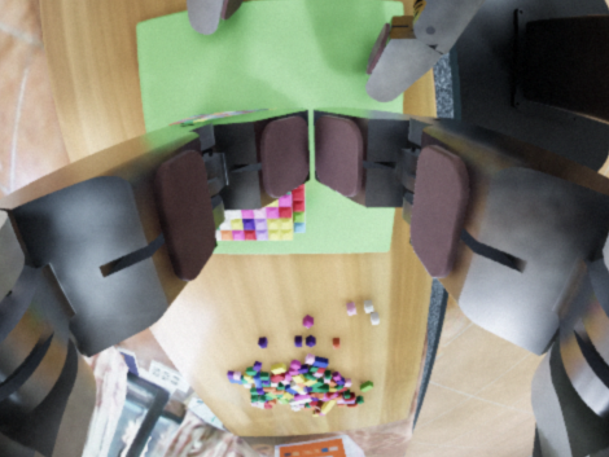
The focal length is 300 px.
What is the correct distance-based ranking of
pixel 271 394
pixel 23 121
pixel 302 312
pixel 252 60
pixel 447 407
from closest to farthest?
pixel 252 60, pixel 302 312, pixel 271 394, pixel 23 121, pixel 447 407

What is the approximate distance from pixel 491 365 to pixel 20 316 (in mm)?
1609

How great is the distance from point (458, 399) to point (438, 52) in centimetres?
172.7

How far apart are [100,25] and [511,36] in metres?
0.550

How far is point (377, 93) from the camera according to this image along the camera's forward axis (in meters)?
0.165

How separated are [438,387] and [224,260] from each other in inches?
55.15

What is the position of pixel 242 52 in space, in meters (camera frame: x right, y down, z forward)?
(-0.043, -0.122, 0.177)

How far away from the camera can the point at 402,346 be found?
1.050ft

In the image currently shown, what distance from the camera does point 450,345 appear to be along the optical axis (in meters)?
1.037

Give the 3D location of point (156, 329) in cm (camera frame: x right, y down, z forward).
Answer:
(-18.0, 12.4, 31.6)

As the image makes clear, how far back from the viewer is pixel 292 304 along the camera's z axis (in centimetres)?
28.7

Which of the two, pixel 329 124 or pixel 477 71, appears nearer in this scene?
pixel 329 124

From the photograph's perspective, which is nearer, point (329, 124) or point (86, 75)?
point (329, 124)

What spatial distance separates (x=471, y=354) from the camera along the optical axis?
42.43 inches

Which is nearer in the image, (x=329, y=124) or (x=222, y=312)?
(x=329, y=124)

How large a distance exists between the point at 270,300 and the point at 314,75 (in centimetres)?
20.7

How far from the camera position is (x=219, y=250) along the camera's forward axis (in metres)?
0.253

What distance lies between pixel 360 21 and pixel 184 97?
138 millimetres

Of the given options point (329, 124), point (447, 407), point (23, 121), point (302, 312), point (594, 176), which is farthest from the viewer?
point (447, 407)

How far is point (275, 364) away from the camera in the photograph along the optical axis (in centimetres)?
33.7

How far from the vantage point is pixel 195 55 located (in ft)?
0.579

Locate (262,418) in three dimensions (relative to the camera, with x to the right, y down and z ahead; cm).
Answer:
(-6.8, 31.4, 41.6)

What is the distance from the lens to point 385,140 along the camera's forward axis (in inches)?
3.77
